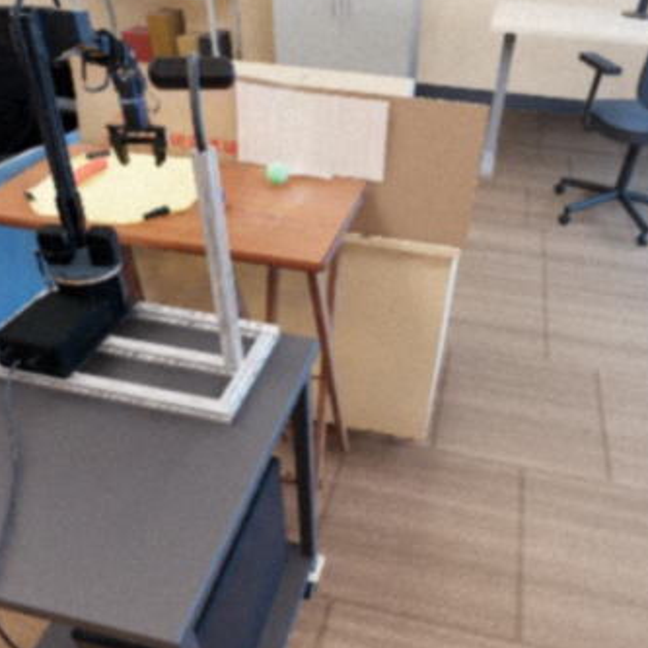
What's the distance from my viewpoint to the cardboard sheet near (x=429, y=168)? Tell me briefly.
Depth: 1.13 m.

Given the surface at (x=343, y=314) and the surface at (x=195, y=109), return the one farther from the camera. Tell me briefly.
Probably the surface at (x=343, y=314).

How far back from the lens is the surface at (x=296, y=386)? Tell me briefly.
0.78 m or so.

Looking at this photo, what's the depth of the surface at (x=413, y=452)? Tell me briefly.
1.59 m.

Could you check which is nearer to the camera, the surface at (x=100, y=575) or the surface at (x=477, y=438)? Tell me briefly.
The surface at (x=100, y=575), it seems.

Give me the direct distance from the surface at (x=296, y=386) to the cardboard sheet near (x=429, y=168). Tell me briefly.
The distance is about 0.57 m.

